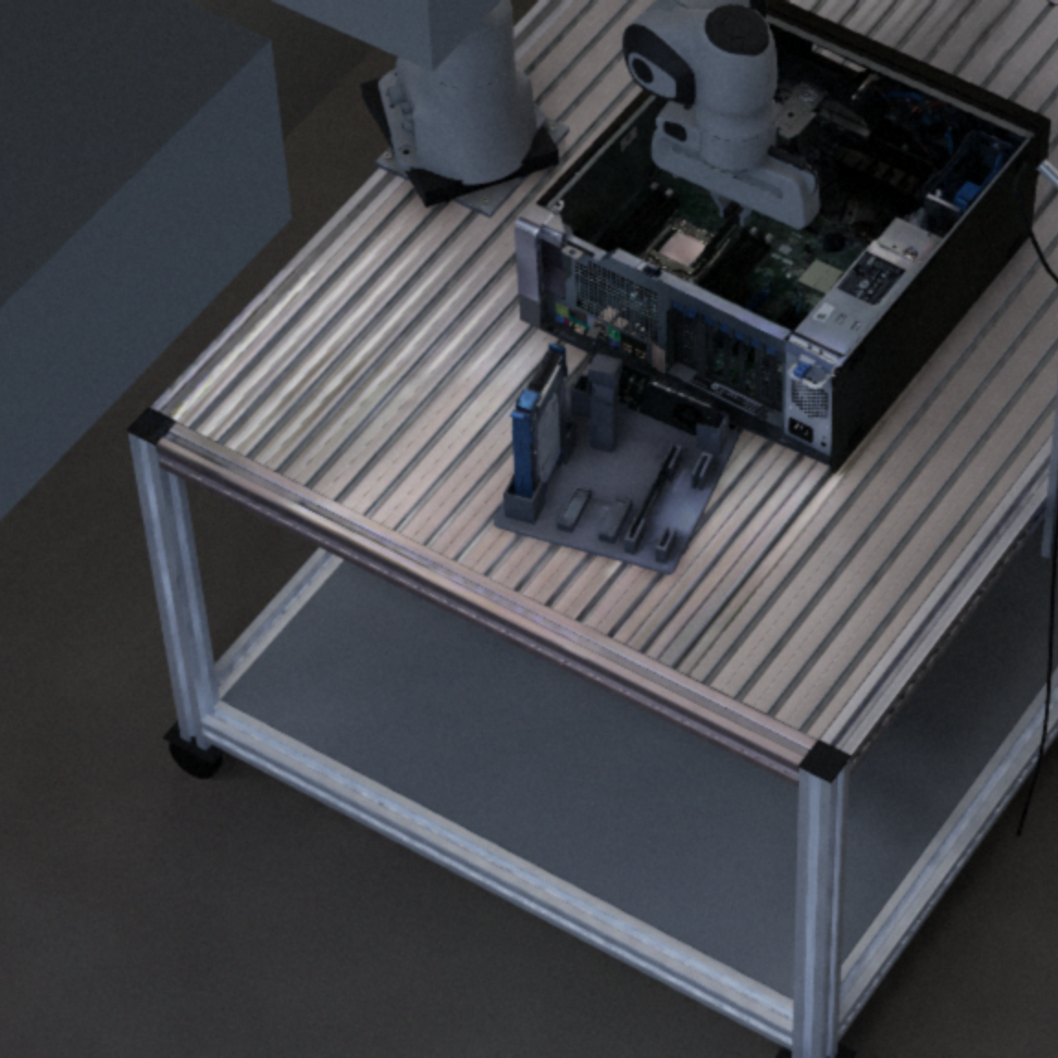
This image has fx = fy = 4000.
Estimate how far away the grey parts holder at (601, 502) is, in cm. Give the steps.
Real size: about 17.4 cm
Edges: (562, 445), (703, 513)
Size in the image = sqrt((703 - 562)^2 + (513 - 445)^2) = 157 px
Depth = focal length * real size / size in the image = 4000 * 17.4 / 157 = 443.3 cm
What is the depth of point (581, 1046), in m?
4.729
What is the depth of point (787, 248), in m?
4.614
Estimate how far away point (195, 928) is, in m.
4.844
